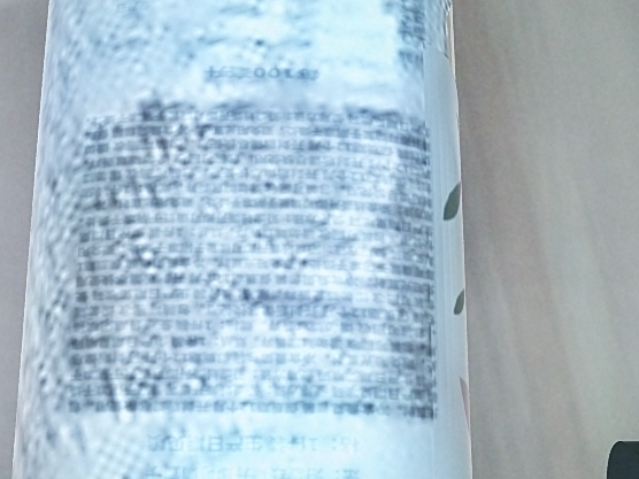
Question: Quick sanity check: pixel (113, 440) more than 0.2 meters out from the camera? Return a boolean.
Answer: false

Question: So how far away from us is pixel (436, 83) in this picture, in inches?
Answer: 5.2 inches

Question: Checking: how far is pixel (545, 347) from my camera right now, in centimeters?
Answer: 18.0 centimeters

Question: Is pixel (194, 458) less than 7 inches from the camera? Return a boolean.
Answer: true

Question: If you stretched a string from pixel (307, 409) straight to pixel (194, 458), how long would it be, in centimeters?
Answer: 1.4 centimeters

